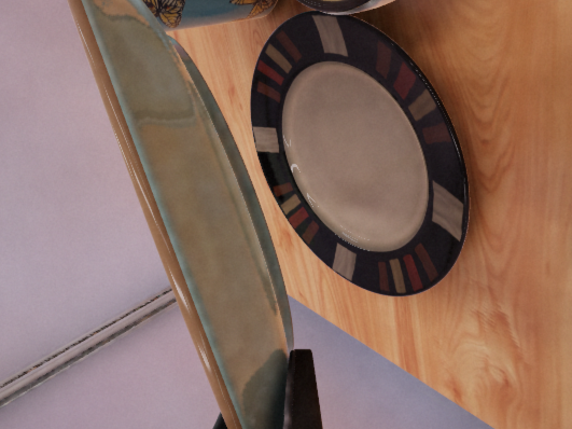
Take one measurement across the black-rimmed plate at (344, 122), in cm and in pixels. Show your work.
Real size ≈ 21.3 cm
Edge pixels: (291, 17), (428, 289)
Apparent size = √((428 − 291)² + (289 − 17)²) = 305 px
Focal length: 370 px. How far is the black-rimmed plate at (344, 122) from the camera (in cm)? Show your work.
Depth = focal length × real size / apparent size = 370 × 21.3 / 305 = 25.8 cm
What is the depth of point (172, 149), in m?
0.063
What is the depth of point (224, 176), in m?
0.076
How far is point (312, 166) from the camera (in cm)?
33.6
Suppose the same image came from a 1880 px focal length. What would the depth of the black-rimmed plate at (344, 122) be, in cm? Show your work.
Depth = focal length × real size / apparent size = 1880 × 21.3 / 305 = 131.3 cm
